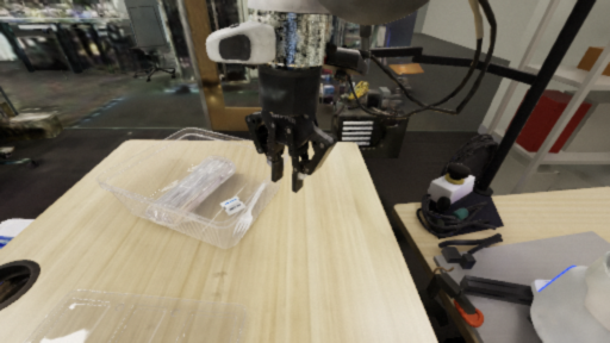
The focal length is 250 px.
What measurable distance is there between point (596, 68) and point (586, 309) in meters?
1.39

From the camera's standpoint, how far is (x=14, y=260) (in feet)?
1.34

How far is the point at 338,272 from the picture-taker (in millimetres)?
407

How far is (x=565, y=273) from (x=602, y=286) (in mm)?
80

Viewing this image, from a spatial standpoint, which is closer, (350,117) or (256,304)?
(256,304)

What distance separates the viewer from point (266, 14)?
0.763ft

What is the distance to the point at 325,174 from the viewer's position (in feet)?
2.05

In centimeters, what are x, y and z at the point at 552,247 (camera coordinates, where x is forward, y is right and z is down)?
(56.5, 55.4, 16.9)

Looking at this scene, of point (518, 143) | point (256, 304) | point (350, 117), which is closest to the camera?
point (256, 304)

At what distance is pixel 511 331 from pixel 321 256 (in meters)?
0.34

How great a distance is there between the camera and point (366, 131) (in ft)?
7.29

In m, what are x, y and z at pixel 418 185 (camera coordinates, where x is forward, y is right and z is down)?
(2.072, 0.935, 0.113)

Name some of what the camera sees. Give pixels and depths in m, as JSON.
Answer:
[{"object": "small white packet", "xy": [231, 207], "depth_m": 0.510}, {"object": "clear plastic container", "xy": [246, 182], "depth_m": 0.587}, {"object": "emergency stop switch", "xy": [459, 188], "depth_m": 0.620}]

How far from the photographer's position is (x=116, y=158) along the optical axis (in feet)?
2.15

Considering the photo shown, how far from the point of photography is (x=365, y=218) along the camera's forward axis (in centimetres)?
50.6

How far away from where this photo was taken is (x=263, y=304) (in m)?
0.36

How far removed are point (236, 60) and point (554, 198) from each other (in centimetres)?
93.7

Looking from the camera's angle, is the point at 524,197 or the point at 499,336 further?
the point at 524,197
